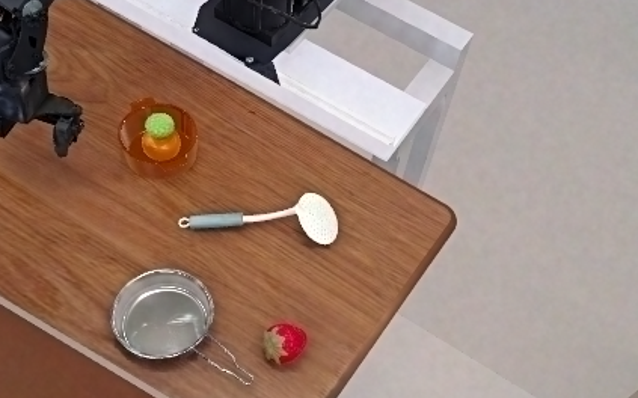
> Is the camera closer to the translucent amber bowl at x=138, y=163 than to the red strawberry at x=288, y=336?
no
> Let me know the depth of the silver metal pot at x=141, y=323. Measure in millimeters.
772 mm
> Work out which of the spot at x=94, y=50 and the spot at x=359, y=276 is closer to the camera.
the spot at x=359, y=276
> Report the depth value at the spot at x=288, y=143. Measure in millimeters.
915 mm
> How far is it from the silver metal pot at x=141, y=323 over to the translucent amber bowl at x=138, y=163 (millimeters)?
179 mm
